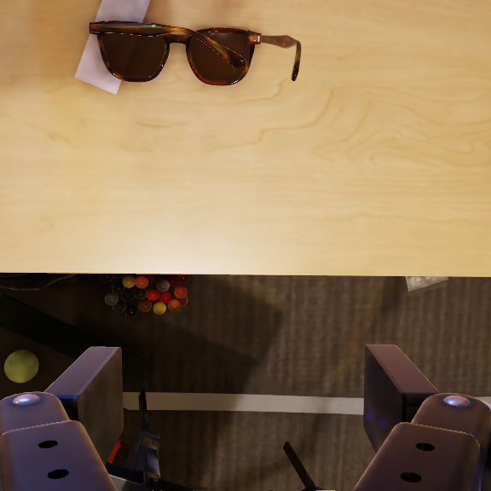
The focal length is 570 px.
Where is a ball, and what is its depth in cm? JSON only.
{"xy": [22, 369], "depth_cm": 115.3}
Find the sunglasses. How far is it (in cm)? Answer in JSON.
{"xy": [233, 53], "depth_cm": 39.7}
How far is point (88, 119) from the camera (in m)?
0.47
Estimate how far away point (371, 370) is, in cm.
13.9
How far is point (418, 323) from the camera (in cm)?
141.3
